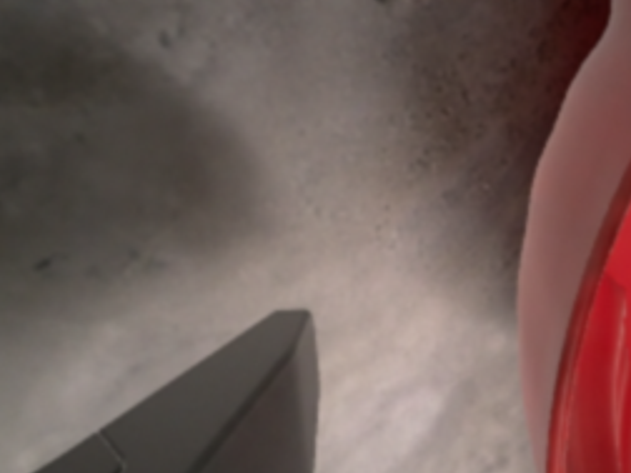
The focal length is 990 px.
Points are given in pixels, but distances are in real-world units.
direct distance the spot at pixel x=239, y=6–the spot at pixel x=386, y=319: 0.054 m
camera-nearest of the spot at pixel x=507, y=471 and the spot at pixel x=146, y=118: the spot at pixel x=146, y=118
greater camera distance (the spot at pixel x=239, y=6, the spot at pixel x=552, y=346): the spot at pixel x=239, y=6
nearer item, the spot at pixel x=349, y=116 vs the spot at pixel x=482, y=464: the spot at pixel x=349, y=116
the spot at pixel x=386, y=319 depth estimate: 0.150 m
